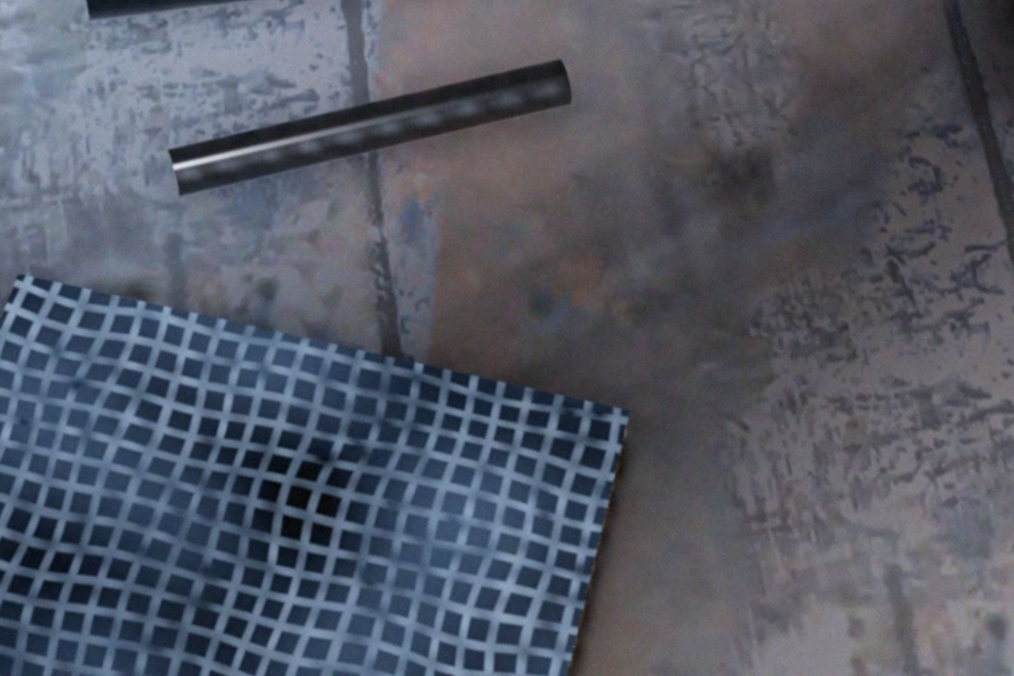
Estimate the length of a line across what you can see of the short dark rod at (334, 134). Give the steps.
True span ≈ 7.0 cm
Edges: (171, 173), (568, 79)
Apparent span = sqrt((568 - 171)^2 + (173 - 79)^2) = 408 px
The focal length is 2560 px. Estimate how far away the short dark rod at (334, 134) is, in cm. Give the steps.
Distance from the camera = focal length * true span / apparent span = 2560 * 7.0 / 408 = 43.9 cm
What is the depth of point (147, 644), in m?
0.380
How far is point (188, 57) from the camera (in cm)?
45.3
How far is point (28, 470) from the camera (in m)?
0.393
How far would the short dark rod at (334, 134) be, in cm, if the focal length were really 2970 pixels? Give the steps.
Distance from the camera = focal length * true span / apparent span = 2970 * 7.0 / 408 = 51.0 cm
